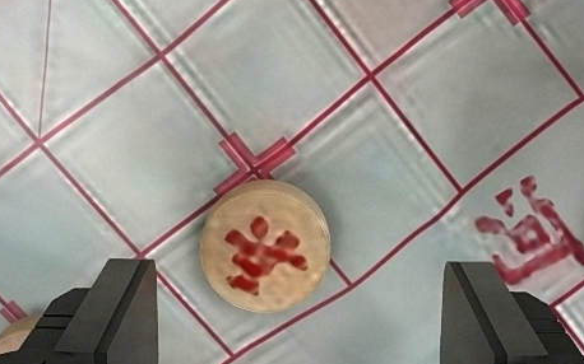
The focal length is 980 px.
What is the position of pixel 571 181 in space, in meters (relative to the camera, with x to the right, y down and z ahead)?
(0.055, 0.000, 0.191)

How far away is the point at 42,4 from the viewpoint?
18.2 cm

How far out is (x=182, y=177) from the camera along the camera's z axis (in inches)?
7.47

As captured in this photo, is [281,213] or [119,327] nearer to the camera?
[119,327]

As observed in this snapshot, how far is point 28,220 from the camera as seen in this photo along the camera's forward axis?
192mm

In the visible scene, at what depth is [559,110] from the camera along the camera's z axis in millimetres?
187

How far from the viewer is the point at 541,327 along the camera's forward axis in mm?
136

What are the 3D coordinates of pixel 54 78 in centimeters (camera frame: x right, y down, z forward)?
(-4.5, -2.0, 18.5)

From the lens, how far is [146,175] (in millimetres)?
190

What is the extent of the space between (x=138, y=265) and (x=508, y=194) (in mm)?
79

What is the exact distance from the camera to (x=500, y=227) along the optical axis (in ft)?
0.633

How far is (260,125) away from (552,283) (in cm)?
6.7

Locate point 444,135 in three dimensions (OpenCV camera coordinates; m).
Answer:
(0.029, -0.009, 0.188)

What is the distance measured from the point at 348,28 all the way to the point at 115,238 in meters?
0.062

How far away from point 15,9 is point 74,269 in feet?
0.171

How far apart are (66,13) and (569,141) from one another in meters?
0.099

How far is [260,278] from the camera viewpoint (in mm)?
185

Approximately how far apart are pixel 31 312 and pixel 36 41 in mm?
56

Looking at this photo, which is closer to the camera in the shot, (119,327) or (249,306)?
(119,327)

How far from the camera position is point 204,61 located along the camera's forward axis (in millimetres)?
184
